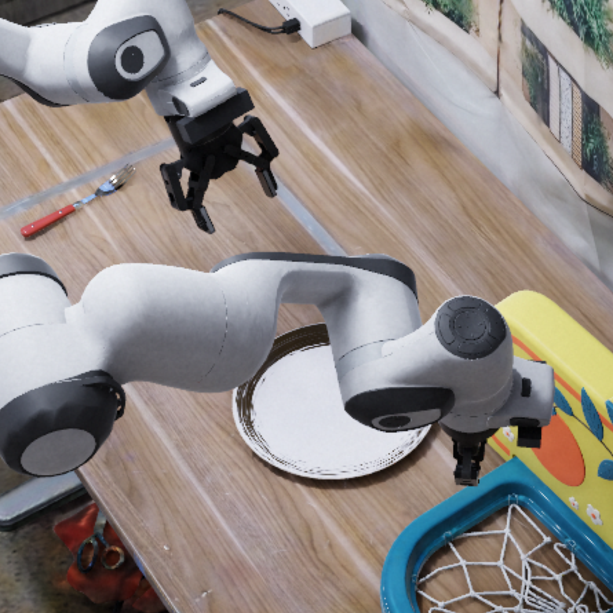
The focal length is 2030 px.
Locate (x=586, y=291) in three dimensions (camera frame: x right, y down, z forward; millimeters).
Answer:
(375, -20, 2710)

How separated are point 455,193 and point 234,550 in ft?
2.209

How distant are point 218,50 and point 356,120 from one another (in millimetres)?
269

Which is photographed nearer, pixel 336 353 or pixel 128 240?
pixel 336 353

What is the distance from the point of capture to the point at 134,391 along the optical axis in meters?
2.630

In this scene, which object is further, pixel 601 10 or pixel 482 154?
pixel 482 154

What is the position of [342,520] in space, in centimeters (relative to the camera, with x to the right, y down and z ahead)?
(4.4, 26.0, 247.2)

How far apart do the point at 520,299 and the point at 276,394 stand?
16.12 inches

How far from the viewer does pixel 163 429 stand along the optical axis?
2.585 m

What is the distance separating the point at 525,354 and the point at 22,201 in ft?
2.906

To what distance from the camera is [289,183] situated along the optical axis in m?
2.881

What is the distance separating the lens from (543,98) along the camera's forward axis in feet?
8.686

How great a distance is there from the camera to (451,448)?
2539mm

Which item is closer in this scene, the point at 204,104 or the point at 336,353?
the point at 336,353

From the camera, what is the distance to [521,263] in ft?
9.024

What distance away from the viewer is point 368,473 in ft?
8.203

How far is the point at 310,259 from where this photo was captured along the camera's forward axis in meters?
1.999
